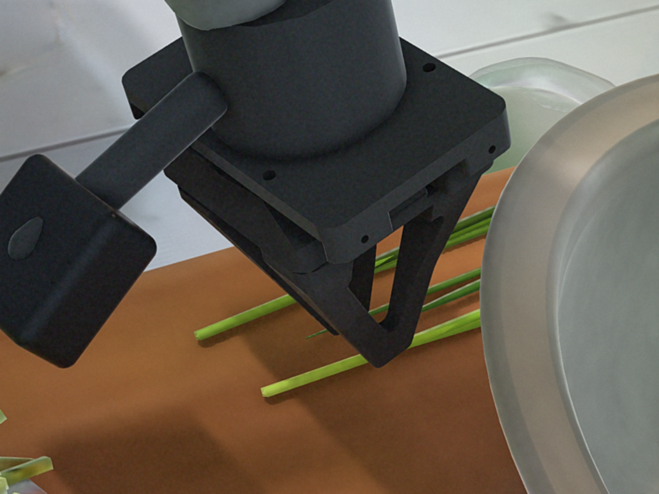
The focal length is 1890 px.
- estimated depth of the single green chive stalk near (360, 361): 60.1 centimeters.
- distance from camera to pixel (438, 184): 52.6 centimeters.
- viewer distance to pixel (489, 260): 50.5 centimeters.
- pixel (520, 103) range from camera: 109.6 centimeters.
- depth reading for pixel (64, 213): 48.3 centimeters.
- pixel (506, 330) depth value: 48.5 centimeters.
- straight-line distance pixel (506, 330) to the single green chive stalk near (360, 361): 12.2 centimeters.
